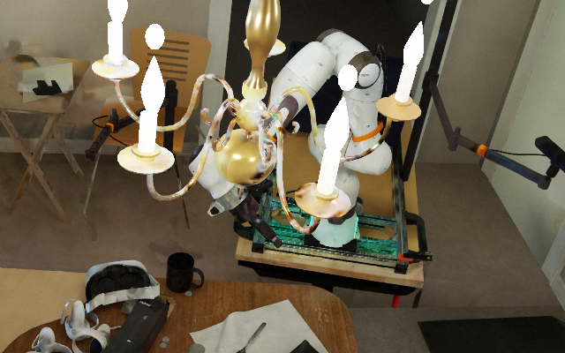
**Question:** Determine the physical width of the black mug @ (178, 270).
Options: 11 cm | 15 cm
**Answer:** 11 cm

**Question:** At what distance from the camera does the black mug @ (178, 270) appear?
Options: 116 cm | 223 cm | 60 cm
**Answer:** 223 cm

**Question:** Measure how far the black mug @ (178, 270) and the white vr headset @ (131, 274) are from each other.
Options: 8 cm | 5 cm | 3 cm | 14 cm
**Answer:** 14 cm

